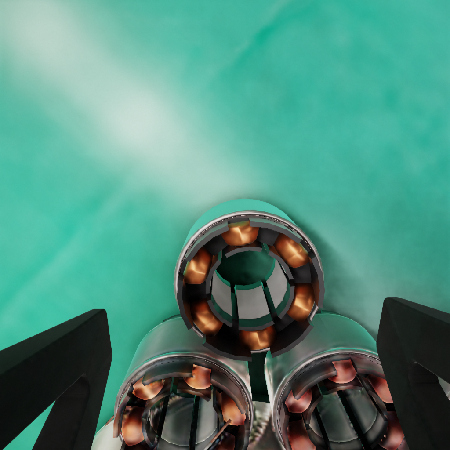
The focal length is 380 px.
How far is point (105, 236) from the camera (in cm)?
14.5
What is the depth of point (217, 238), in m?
0.112
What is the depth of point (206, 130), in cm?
13.7
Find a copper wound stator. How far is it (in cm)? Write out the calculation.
Pixel: (238, 332)
Opposite edges: (218, 355), (281, 210)
Apparent size = √((281 − 218)² + (355 − 210)²) = 158 px
Real size ≈ 4.5 cm
Distance = focal length × real size / apparent size = 380 × 4.5 / 158 = 10.8 cm
